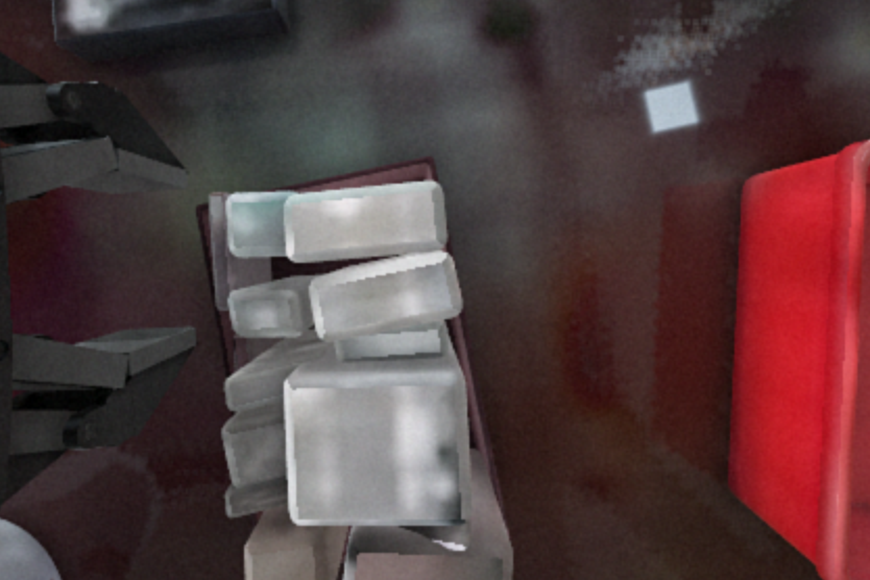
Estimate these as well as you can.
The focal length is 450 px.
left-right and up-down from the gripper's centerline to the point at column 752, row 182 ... 23.0 cm right / 3.1 cm up
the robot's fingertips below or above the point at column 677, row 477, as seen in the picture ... above
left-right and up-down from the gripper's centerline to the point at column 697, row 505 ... 21.2 cm right / 10.9 cm down
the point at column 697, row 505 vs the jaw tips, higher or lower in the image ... lower
